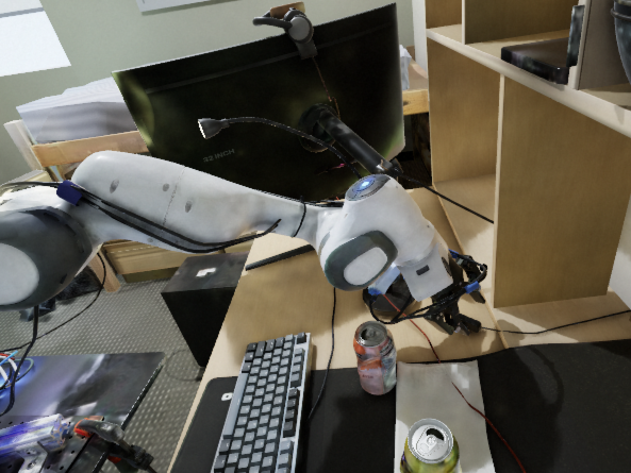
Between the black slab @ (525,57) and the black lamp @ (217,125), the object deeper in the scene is the black lamp.
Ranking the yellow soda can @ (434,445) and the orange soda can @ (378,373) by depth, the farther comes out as the orange soda can.
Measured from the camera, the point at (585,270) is 0.654 m away.
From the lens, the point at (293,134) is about 0.883 m away.
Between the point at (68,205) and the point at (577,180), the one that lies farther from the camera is the point at (577,180).
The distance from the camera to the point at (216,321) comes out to 1.663 m.
